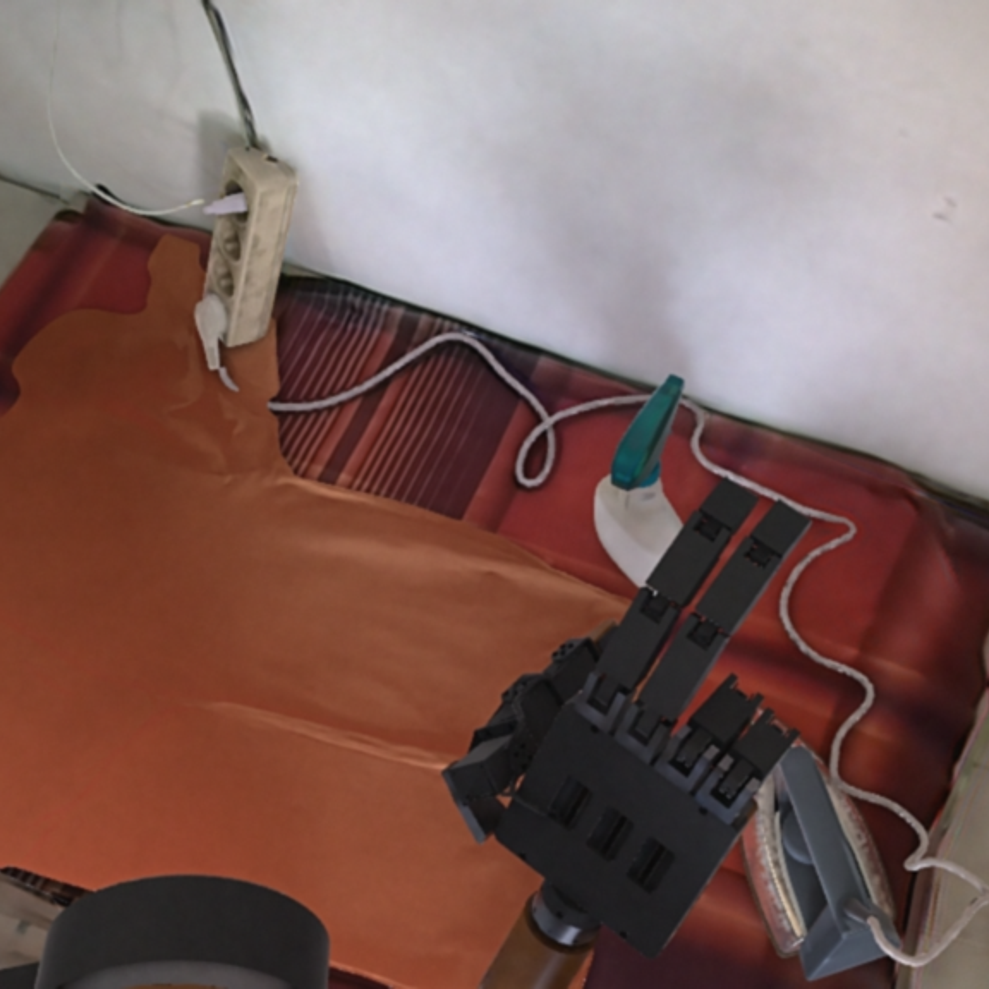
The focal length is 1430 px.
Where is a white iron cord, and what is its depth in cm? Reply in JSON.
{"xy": [922, 849], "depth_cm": 115.1}
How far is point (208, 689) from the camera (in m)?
1.21
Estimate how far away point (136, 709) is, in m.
1.19
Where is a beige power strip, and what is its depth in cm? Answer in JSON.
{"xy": [239, 303], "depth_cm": 131.2}
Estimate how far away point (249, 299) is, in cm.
131.8
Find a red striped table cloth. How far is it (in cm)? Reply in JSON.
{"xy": [934, 543], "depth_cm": 128.9}
